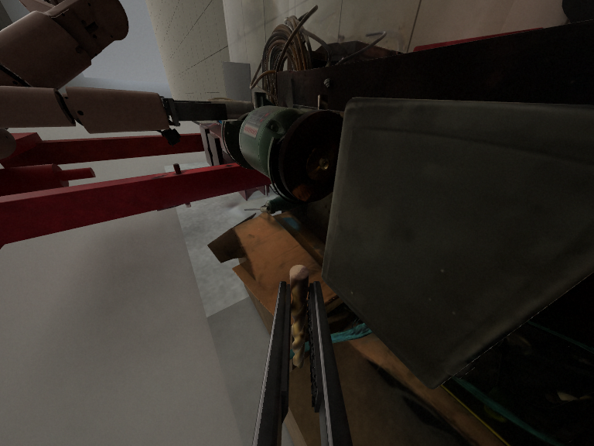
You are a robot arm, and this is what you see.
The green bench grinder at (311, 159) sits 31.2 cm from the camera.
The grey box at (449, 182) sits 9.7 cm from the camera.
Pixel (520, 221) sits 8.1 cm from the camera.
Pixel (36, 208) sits 47.3 cm from the camera.
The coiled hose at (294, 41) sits 88.0 cm from the camera.
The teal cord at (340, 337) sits 34.8 cm from the camera.
